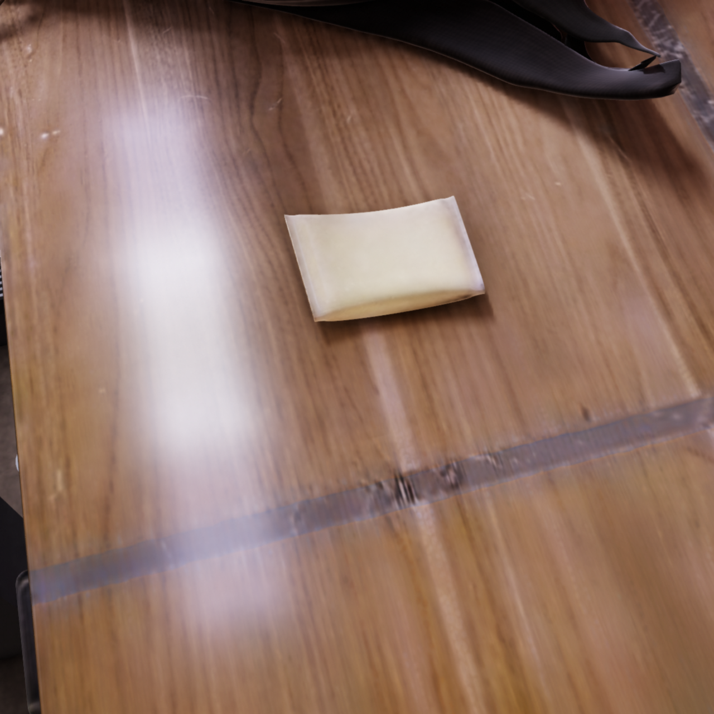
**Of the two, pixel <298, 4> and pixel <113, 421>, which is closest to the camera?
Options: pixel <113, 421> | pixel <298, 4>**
pixel <113, 421>

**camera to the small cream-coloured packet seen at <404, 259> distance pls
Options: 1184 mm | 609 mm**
609 mm

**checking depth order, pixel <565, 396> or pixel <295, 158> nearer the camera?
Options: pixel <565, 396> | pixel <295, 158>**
pixel <565, 396>

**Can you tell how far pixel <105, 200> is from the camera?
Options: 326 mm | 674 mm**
674 mm

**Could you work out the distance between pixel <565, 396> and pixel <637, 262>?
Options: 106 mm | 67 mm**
106 mm

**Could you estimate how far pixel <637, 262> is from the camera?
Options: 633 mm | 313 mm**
633 mm

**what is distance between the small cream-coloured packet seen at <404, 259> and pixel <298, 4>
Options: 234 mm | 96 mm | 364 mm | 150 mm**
234 mm

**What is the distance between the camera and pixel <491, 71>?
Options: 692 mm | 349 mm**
692 mm

